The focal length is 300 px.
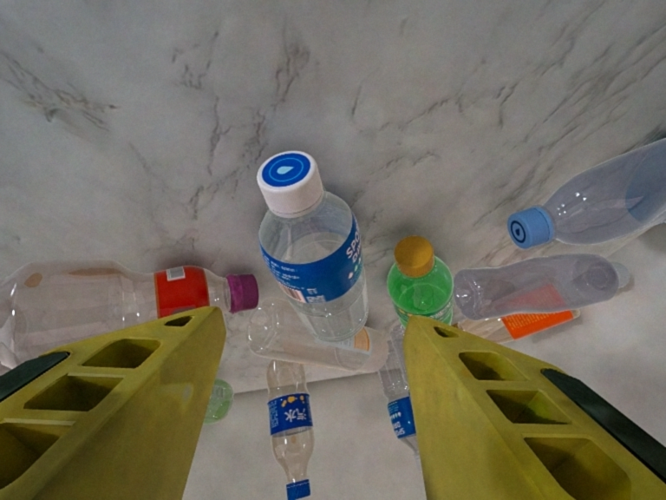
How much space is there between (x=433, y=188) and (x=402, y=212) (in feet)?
0.095

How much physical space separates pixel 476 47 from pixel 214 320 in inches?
6.85

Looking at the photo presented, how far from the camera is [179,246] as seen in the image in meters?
0.221

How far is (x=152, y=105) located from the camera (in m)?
0.143

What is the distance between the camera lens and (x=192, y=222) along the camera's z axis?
0.673ft

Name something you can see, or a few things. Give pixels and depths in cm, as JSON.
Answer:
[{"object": "plastic bottle without label", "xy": [478, 302], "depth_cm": 30.4}]

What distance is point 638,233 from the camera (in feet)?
1.182

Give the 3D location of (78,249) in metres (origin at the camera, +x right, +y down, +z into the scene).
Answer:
(-0.171, 0.000, 0.203)

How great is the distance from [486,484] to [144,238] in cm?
22.6

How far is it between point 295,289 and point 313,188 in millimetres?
68

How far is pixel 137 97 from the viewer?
13.9 cm

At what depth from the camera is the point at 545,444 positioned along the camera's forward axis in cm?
4.9

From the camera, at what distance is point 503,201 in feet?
0.845

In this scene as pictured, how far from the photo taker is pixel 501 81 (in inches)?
6.66

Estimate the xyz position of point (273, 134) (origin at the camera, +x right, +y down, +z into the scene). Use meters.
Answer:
(-0.033, -0.064, 0.166)

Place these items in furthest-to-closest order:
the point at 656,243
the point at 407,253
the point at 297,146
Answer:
the point at 656,243 → the point at 407,253 → the point at 297,146

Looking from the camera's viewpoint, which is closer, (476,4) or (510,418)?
(510,418)

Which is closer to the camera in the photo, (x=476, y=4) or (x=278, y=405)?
(x=476, y=4)
